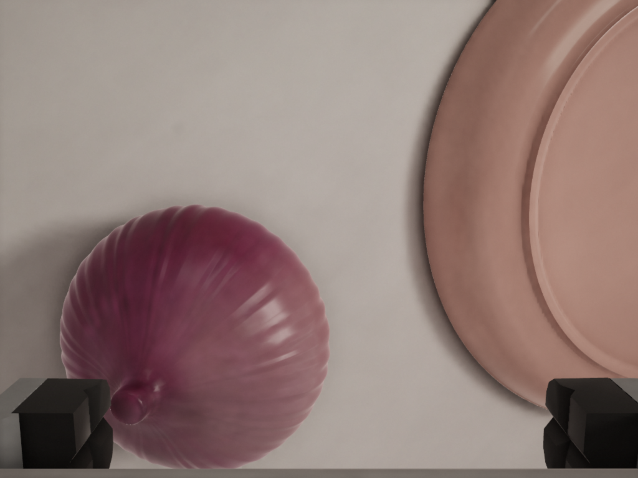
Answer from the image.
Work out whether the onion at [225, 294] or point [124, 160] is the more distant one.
point [124, 160]
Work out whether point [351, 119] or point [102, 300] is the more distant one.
point [351, 119]
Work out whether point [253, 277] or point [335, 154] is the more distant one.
point [335, 154]
